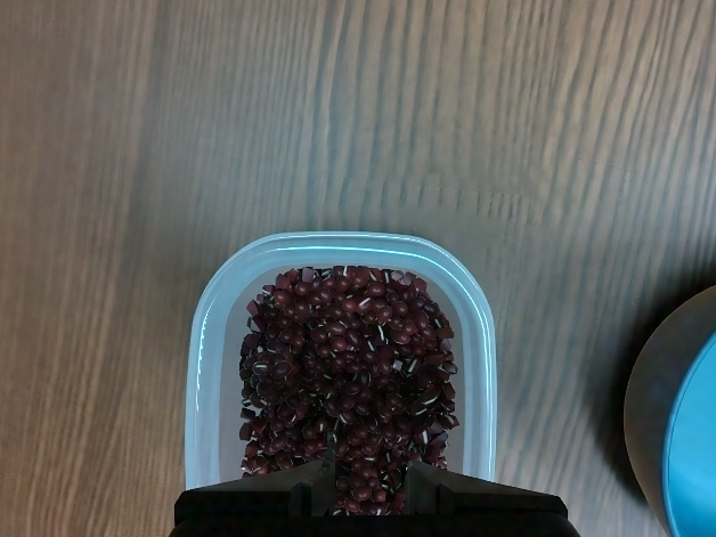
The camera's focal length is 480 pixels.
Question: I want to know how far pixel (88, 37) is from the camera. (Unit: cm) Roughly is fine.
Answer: 24 cm

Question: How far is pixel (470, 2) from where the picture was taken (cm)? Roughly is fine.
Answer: 24 cm

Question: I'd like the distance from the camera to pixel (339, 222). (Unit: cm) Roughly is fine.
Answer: 25 cm

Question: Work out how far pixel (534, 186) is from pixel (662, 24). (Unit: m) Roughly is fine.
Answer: 0.10 m

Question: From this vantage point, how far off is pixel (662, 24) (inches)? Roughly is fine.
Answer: 9 in

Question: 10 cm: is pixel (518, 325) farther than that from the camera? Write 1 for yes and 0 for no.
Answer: 1

